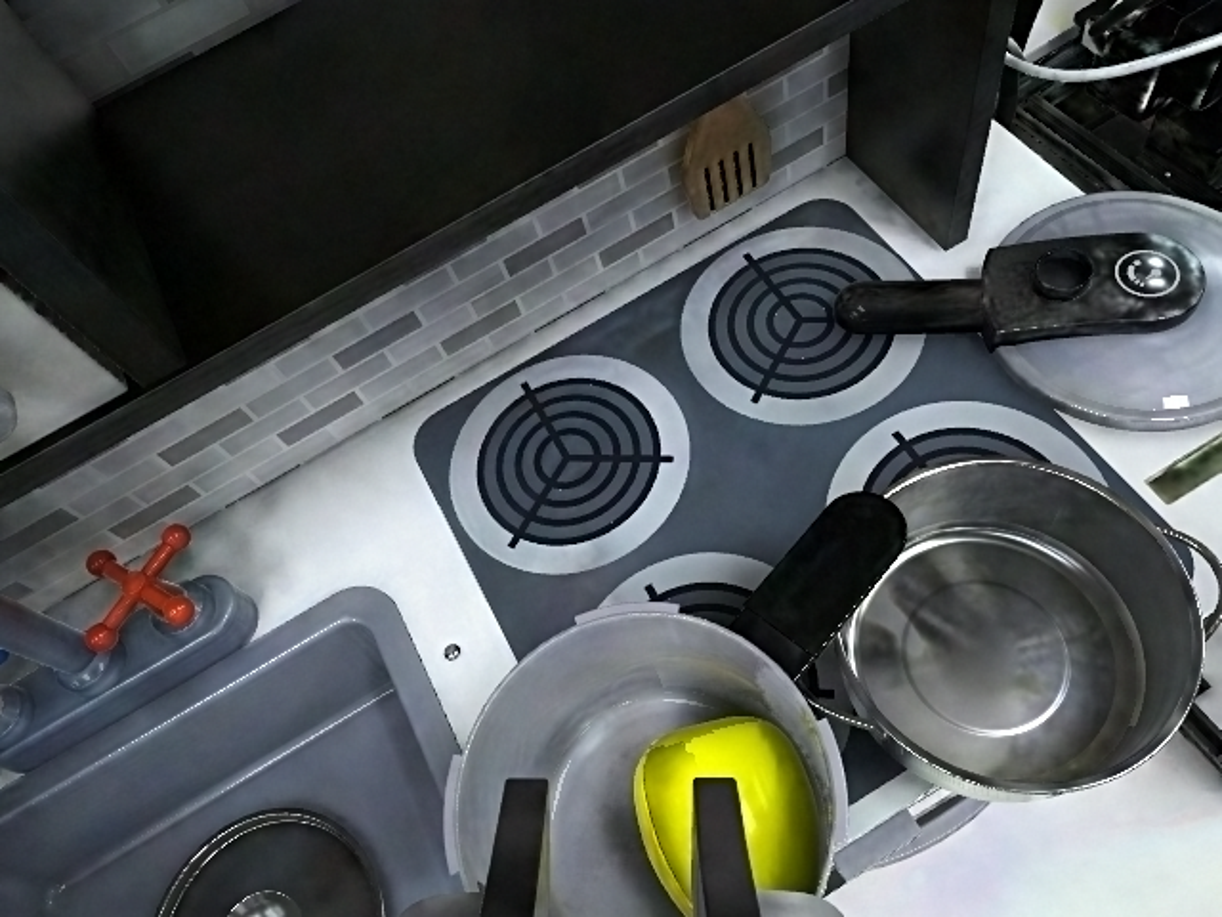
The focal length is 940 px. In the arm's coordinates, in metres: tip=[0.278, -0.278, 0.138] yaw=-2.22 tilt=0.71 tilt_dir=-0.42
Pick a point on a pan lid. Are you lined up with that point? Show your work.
Pan lid: pixel (1081, 295)
Where the gripper would land, going straight down: (715, 894)
Gap right in the picture: about 0.170 m
Gap up in the picture: about 0.239 m
Picture right, in the arm's axes = (cos(yaw), sin(yaw)) = (cos(-2.22), sin(-2.22)) = (-0.605, -0.797)
Picture up, in the arm's axes = (-sin(yaw), cos(yaw)) = (0.797, -0.605)
Move = gap right * picture right + gap up * picture up = 0.170 * (-0.605, -0.797) + 0.239 * (0.797, -0.605) = (0.088, -0.280) m
Goal = tip + move = (0.278, -0.278) + (0.088, -0.280) = (0.366, -0.558) m
Distance to move = sqrt(0.088^2 + (-0.280)^2) = 0.294 m
Lined up (within 0.02 m)? 0.294 >= 0.02, so no
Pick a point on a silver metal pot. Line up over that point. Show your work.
Silver metal pot: pixel (1058, 639)
Where the gripper would land, going straight down: (715, 894)
Gap right in the picture: about 0.134 m
Gap up in the picture: about 0.093 m
Picture right, in the arm's axes = (cos(yaw), sin(yaw)) = (cos(-2.22), sin(-2.22)) = (-0.605, -0.797)
Picture up, in the arm's axes = (-sin(yaw), cos(yaw)) = (0.797, -0.605)
Move = gap right * picture right + gap up * picture up = 0.134 * (-0.605, -0.797) + 0.093 * (0.797, -0.605) = (-0.007, -0.163) m
Goal = tip + move = (0.278, -0.278) + (-0.007, -0.163) = (0.271, -0.441) m
Distance to move = sqrt((-0.007)^2 + (-0.163)^2) = 0.163 m
Already lined up (within 0.02 m)? 0.163 >= 0.02, so no
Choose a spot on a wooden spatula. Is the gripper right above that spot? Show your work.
Wooden spatula: pixel (734, 138)
Where the gripper would land, going straight down: (715, 894)
Gap right in the picture: about 0.027 m
Gap up in the picture: about 0.318 m
Picture right, in the arm's axes = (cos(yaw), sin(yaw)) = (cos(-2.22), sin(-2.22)) = (-0.605, -0.797)
Picture up, in the arm's axes = (-sin(yaw), cos(yaw)) = (0.797, -0.605)
Move = gap right * picture right + gap up * picture up = 0.027 * (-0.605, -0.797) + 0.318 * (0.797, -0.605) = (0.237, -0.214) m
Goal = tip + move = (0.278, -0.278) + (0.237, -0.214) = (0.515, -0.492) m
Distance to move = sqrt(0.237^2 + (-0.214)^2) = 0.319 m
Lined up (within 0.02 m)? 0.319 >= 0.02, so no
